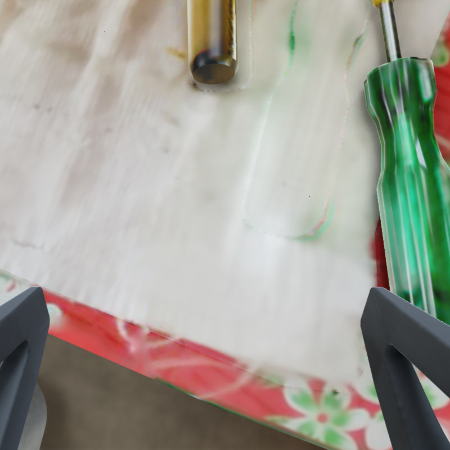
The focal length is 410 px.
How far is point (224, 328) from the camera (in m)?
0.17
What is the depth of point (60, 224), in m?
0.18
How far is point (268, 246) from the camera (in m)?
0.17
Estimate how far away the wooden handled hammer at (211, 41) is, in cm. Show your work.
Actual span ≈ 2.0 cm
Opposite edges: (188, 42), (237, 41)
Apparent span = sqrt((237 - 188)^2 + (42 - 41)^2) = 49 px
Distance from the camera = focal length * actual span / apparent span = 410 * 2.0 / 49 = 16.7 cm
